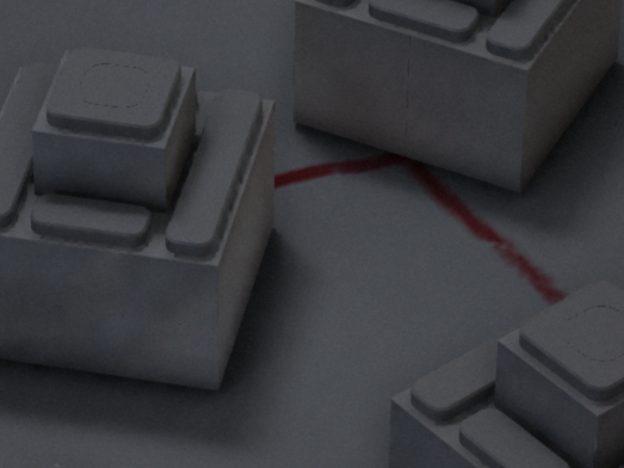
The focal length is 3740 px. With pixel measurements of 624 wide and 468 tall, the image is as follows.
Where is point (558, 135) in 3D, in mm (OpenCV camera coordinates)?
(31, -13, 478)

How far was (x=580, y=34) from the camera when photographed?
1.552 ft

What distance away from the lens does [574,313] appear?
1.329 feet

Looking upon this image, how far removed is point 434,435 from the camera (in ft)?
1.335

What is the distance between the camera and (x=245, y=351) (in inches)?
17.58

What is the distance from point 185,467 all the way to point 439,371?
0.036 meters

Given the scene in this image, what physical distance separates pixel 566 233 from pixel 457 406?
61 millimetres

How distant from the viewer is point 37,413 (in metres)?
0.438

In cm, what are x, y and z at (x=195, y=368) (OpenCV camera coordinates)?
(-1.4, 1.6, 43.9)

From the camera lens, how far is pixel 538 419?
40.4 centimetres

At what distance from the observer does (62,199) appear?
0.434 meters

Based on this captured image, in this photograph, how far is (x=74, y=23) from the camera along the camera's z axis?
0.497 m

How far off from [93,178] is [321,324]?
0.036 m

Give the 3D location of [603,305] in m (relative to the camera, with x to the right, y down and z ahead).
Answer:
(0.032, 0.008, 0.406)

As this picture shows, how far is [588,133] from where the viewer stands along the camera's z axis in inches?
18.90
